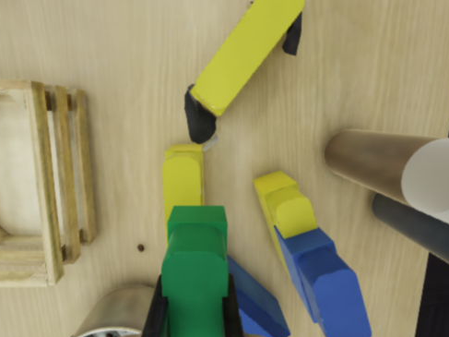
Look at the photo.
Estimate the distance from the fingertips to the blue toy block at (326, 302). The gap is 8.6 cm.
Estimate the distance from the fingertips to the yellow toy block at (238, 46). The gap is 14.4 cm.
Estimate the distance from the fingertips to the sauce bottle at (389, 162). The gap is 14.4 cm.
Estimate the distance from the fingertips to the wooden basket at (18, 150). The gap is 21.8 cm.
